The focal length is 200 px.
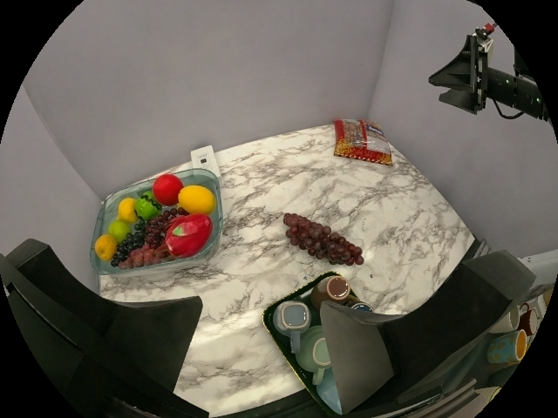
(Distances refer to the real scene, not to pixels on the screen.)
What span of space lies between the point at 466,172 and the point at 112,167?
3.958 feet

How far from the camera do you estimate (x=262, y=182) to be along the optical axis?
1.818 feet

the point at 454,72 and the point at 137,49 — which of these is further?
the point at 137,49

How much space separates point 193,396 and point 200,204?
16.22 inches

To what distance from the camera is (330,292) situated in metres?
0.293

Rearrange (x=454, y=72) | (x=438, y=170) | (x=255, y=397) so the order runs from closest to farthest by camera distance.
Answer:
(x=454, y=72)
(x=255, y=397)
(x=438, y=170)

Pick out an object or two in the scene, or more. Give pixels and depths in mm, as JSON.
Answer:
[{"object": "red apple", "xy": [166, 185], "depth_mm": 397}, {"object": "red snack bag", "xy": [355, 141], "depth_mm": 612}, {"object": "yellow fruit", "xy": [203, 195], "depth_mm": 403}, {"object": "red dragon fruit", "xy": [186, 227], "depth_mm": 350}, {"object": "dark red grapes", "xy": [343, 251], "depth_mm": 381}, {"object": "black grapes", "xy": [139, 239], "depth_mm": 394}]

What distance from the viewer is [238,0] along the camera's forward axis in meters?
0.288

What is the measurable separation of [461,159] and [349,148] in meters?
0.430

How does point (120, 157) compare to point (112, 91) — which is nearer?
point (112, 91)

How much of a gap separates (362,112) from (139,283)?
1045 mm

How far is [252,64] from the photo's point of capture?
0.460 meters

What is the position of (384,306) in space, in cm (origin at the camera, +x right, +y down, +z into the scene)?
(22.8, 21.1, 35.1)

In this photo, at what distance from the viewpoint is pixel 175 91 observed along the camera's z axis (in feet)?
1.398

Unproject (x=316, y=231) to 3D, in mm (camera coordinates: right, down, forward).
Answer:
(77, 46, 402)

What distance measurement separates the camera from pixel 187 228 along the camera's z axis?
1.147ft

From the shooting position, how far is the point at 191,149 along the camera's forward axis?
598 millimetres

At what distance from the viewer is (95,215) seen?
1.557ft
